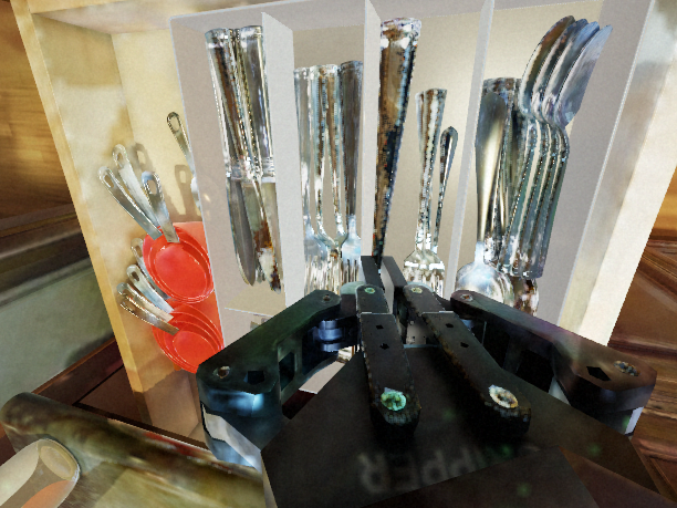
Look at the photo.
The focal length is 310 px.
[INFO] measured depth of the spot at pixel column 539, row 184 (meters): 0.213
[INFO] camera depth of the utensil at column 503, row 87 (meters): 0.197
[INFO] the juice bottle at column 33, row 470 camera range (meters): 0.258
[INFO] the utensil at column 503, row 87 / the juice bottle at column 33, row 470 distance (meters): 0.463
[INFO] larger camera distance the spot at pixel column 662, row 45 or the spot at pixel column 347, row 280: spot at pixel column 347, row 280
[INFO] the spot at pixel column 120, row 230/the spot at pixel column 417, row 364 closer to camera: spot at pixel column 417, row 364
[INFO] measured depth of the spot at pixel column 408, row 19 (meters): 0.126
